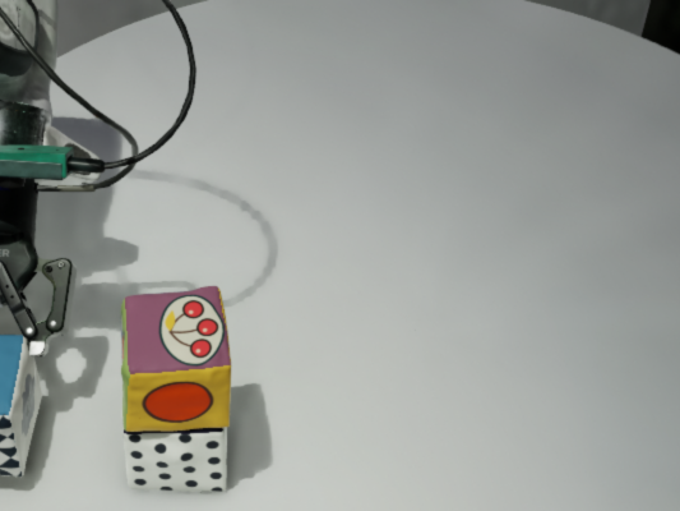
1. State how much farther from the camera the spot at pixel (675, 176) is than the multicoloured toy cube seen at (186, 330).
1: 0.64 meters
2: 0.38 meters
2
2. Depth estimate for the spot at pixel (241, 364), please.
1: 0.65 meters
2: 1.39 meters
2
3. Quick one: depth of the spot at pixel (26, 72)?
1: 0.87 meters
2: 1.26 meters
2
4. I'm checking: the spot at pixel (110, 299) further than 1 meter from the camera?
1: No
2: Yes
2
